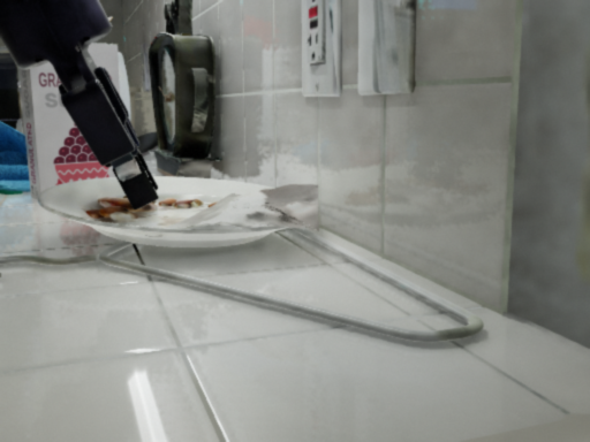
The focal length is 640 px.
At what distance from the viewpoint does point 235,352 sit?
10.37 inches

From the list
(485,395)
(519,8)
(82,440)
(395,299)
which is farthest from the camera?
(395,299)

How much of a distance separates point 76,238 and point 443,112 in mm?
296

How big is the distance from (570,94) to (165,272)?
232mm

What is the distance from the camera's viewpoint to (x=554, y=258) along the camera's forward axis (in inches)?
10.96

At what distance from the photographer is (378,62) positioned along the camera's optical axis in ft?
1.304

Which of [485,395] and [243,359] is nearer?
[485,395]

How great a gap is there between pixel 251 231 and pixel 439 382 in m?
0.204

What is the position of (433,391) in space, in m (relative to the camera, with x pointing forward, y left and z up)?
(0.226, -0.049, -0.060)

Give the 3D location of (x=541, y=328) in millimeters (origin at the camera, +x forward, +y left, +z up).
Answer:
(287, -110, -48)

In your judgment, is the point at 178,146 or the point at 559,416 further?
the point at 178,146

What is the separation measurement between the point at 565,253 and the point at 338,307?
108 millimetres

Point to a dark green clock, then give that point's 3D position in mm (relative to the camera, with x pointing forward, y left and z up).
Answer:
(186, 73), at (795, 135, 184)

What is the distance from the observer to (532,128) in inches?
11.24

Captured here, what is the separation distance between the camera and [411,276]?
0.373 meters

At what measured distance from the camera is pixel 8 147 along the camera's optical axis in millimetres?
855

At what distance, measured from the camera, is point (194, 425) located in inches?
8.06

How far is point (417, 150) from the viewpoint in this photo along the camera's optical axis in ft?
1.202
